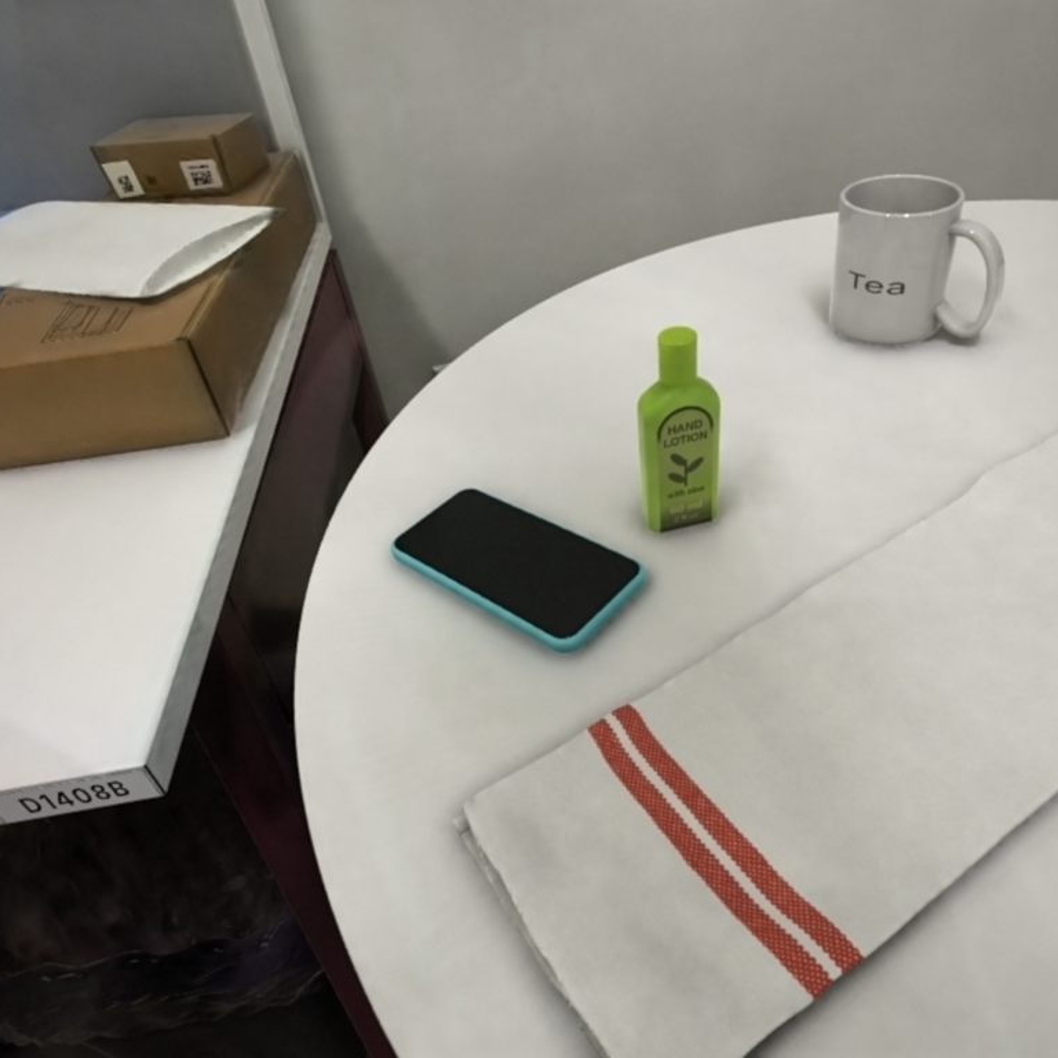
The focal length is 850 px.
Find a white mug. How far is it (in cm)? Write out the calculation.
Pixel: (907, 263)
Opposite edges: (835, 254), (1005, 270)
Span in the image = √((1005 − 835)² + (270 − 254)²) = 171 px
Real span ≈ 11.3 cm
Distance = focal length × real span / span in the image = 850 × 11.3 / 171 = 56.2 cm
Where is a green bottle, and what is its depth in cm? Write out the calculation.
Pixel: (681, 415)
Opposite edges: (639, 456), (718, 452)
Span in the image = √((718 − 639)² + (456 − 452)²) = 79 px
Real span ≈ 4.3 cm
Distance = focal length × real span / span in the image = 850 × 4.3 / 79 = 46.3 cm
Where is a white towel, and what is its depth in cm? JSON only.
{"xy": [798, 806], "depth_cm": 34.3}
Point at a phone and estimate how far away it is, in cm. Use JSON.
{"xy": [559, 609], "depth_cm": 43.4}
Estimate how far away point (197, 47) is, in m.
0.85
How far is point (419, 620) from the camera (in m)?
0.45
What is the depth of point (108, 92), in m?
0.86
